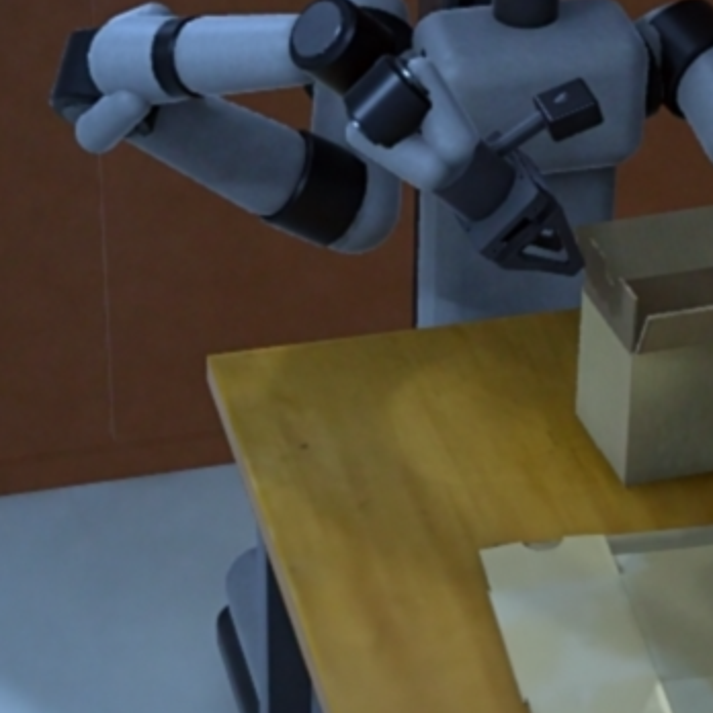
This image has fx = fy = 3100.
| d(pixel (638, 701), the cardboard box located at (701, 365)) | 1.0 feet |
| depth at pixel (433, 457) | 8.3 feet |
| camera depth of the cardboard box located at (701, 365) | 8.0 feet |
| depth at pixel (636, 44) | 8.9 feet |
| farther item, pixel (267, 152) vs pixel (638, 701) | Pixel (267, 152) |
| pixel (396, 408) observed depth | 8.4 feet |
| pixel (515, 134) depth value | 7.6 feet |
